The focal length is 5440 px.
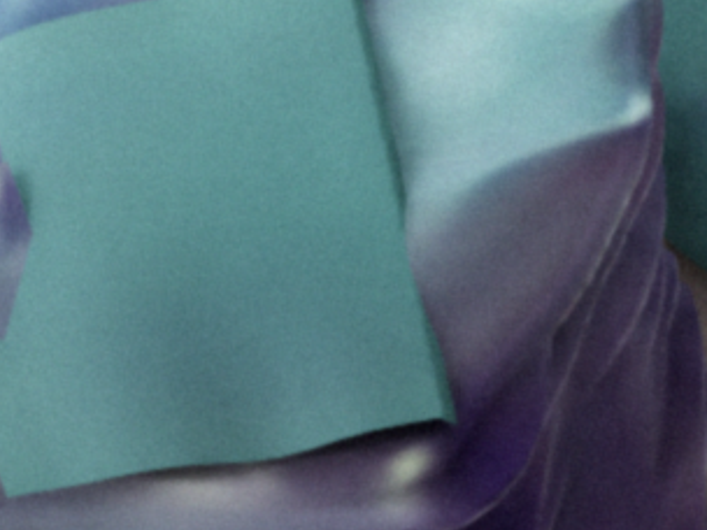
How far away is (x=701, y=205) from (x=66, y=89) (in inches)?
15.55

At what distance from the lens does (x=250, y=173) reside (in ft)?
5.270

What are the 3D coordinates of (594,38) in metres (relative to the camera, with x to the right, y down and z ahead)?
(0.073, -0.069, 1.647)

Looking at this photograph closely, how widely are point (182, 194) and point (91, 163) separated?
1.24 inches

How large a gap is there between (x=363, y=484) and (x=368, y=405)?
0.94 inches

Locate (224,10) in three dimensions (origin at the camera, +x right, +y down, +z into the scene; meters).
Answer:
(-0.039, -0.078, 1.659)

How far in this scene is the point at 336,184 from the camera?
5.242 feet

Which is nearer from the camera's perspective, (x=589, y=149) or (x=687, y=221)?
(x=589, y=149)

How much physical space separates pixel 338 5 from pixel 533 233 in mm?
116

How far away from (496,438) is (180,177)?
0.449ft

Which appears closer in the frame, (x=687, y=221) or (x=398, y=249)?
(x=398, y=249)

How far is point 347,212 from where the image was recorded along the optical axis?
159.0 cm

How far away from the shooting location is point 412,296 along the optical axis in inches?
61.47

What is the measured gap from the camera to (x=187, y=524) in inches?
60.43

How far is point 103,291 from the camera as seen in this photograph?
5.164 feet

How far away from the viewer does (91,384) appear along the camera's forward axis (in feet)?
5.080

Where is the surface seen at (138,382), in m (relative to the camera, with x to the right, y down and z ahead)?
(-0.061, 0.033, 1.547)

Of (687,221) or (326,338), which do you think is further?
(687,221)

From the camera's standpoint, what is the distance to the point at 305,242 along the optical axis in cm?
158.3

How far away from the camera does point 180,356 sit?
155.4 centimetres
